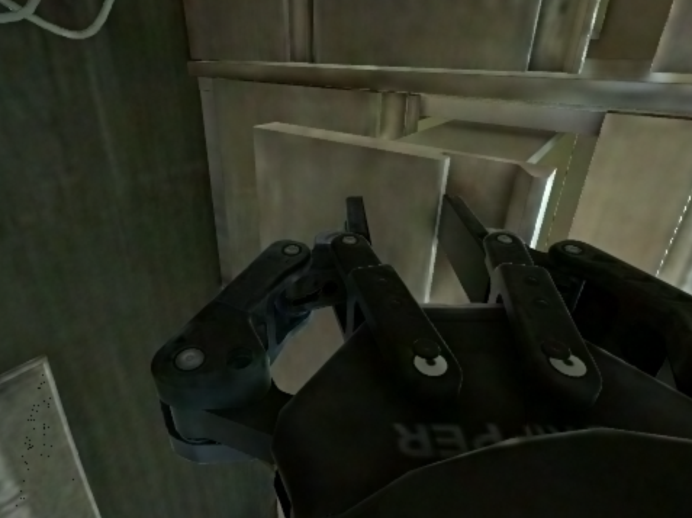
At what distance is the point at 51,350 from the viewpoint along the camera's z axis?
19.94 inches

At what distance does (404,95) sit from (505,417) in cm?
36.7

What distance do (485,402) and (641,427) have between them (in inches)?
1.03

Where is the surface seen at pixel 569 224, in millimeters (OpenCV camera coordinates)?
(438, -73, 792)

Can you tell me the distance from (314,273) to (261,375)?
4.5 centimetres

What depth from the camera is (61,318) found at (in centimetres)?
50.4

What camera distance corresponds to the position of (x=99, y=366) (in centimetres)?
57.4

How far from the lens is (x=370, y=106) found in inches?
15.52

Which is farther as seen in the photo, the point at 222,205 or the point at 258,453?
the point at 222,205

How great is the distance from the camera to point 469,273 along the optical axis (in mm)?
139

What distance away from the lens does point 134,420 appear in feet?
2.175

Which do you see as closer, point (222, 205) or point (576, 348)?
point (576, 348)

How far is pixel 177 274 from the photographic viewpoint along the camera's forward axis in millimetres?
641

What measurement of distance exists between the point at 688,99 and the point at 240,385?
0.346 metres

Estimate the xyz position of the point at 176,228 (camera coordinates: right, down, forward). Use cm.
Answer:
(-27.3, -5.1, 60.9)

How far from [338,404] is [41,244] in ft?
1.736

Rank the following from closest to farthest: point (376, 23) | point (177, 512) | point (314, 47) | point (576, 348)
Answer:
1. point (576, 348)
2. point (376, 23)
3. point (314, 47)
4. point (177, 512)

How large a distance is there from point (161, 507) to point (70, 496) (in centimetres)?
24.1

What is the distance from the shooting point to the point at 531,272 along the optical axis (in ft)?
0.338

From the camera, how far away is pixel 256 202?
1.822 feet

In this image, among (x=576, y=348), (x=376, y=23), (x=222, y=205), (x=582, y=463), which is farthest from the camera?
(x=222, y=205)

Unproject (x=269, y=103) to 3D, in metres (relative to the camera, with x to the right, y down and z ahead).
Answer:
(-0.097, -0.196, 0.469)
